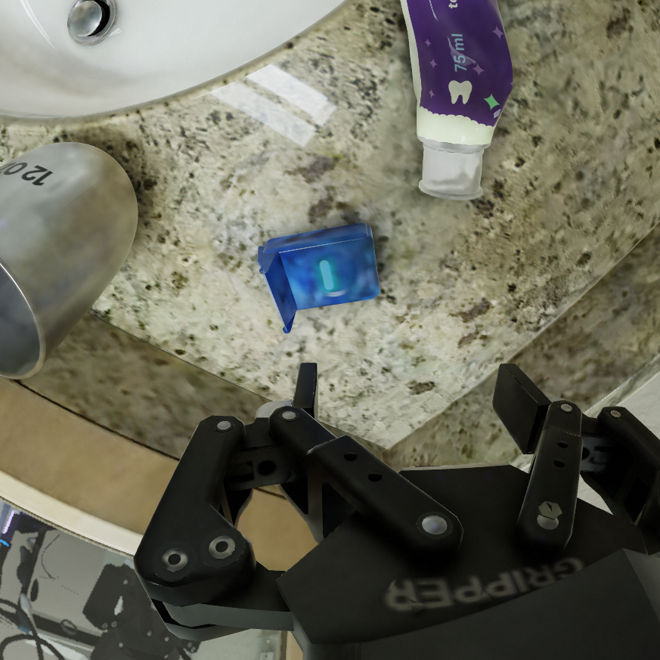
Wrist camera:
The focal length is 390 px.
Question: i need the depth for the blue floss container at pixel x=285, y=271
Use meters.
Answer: about 0.208 meters

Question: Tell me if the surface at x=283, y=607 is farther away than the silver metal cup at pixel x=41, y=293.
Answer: no

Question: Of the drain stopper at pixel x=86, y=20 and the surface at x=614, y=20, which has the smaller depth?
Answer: the surface at x=614, y=20

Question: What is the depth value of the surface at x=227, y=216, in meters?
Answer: about 0.206 meters

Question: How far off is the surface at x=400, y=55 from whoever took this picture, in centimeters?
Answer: about 15.0 centimeters

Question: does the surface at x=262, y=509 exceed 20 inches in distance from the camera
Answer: no

